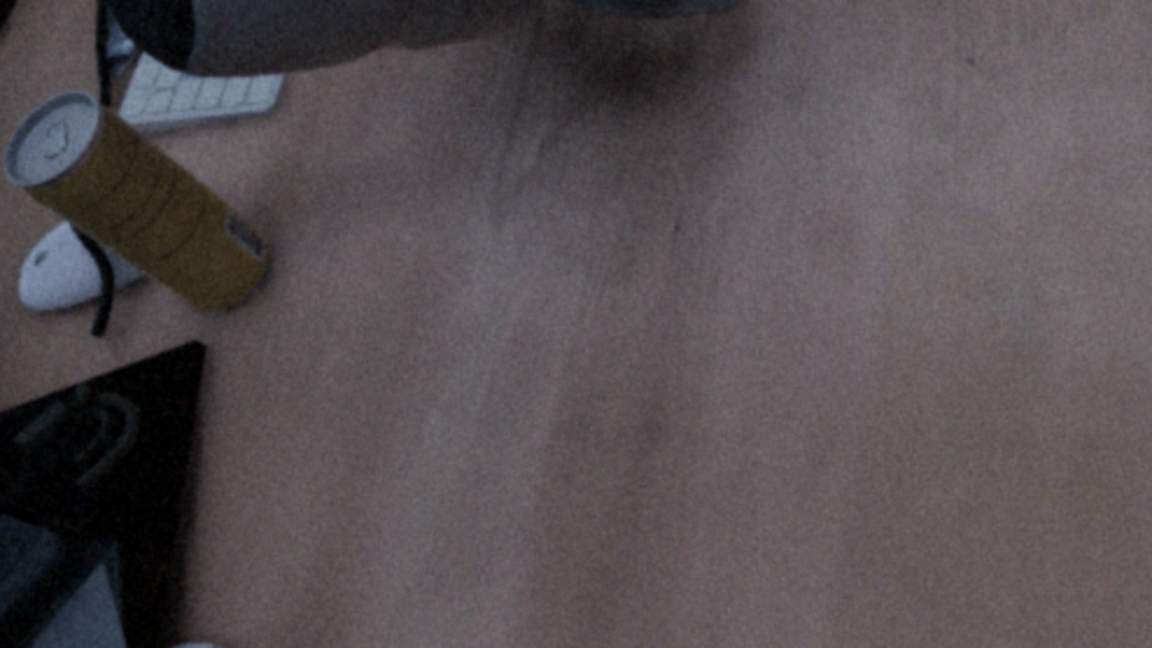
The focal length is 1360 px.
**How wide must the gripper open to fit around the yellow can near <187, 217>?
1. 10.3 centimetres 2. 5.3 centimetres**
2.

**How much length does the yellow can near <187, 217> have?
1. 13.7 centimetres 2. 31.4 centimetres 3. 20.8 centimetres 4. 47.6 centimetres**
1.

